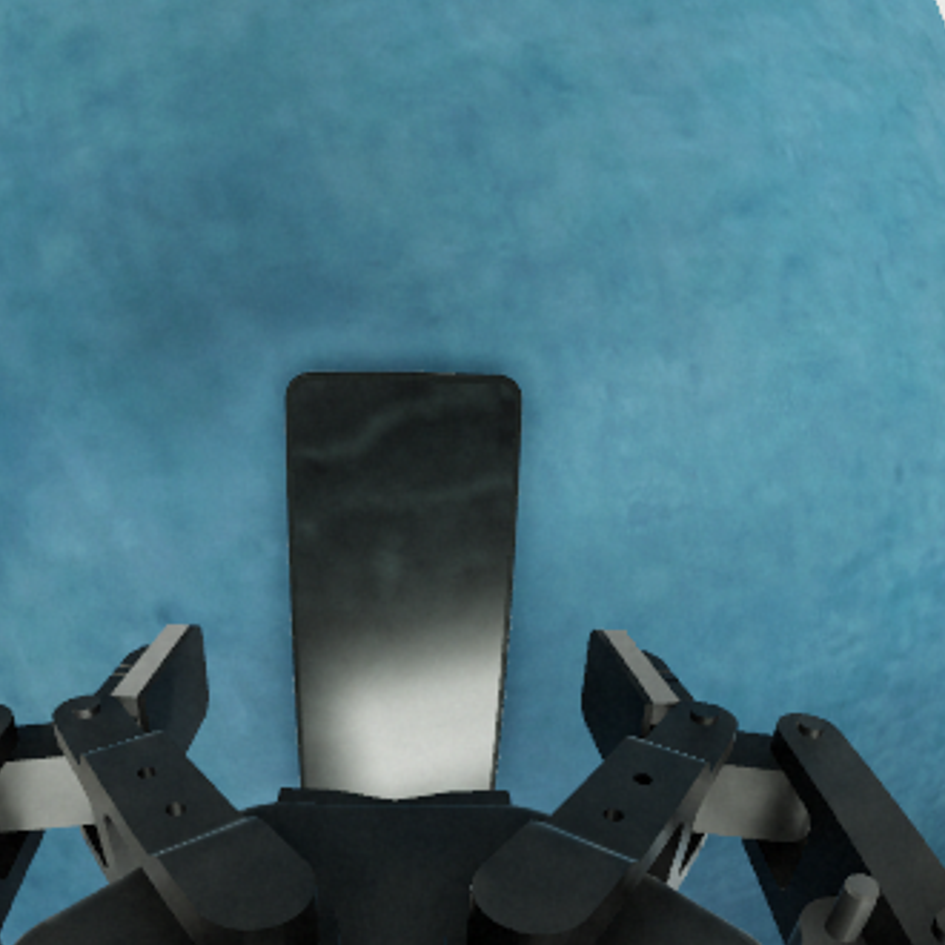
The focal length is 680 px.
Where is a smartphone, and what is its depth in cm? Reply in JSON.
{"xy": [376, 694], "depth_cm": 22.6}
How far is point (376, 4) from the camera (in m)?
0.16
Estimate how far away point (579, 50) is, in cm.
16.7
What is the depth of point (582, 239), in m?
0.19
